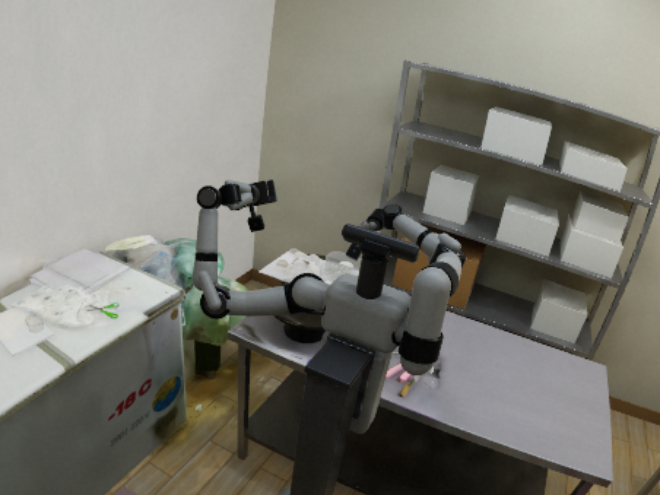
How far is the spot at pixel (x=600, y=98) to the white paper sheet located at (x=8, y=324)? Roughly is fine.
3.0 meters
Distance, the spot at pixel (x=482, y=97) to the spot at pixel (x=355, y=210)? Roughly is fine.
1.1 meters
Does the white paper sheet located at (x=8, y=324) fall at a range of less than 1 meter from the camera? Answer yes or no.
no
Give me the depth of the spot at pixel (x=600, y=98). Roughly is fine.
2.2 meters
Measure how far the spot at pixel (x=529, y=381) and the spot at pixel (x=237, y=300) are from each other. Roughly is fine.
1.2 meters
